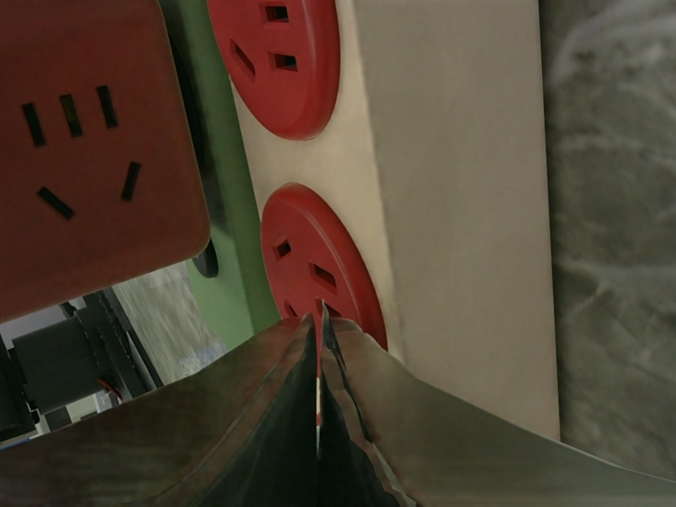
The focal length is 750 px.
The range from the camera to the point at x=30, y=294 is 136 millimetres.
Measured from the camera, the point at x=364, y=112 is 93 millimetres away.
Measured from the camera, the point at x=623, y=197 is 100 millimetres away.
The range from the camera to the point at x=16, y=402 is 547 millimetres.
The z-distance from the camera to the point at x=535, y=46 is 101 millimetres.
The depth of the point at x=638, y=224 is 99 millimetres.
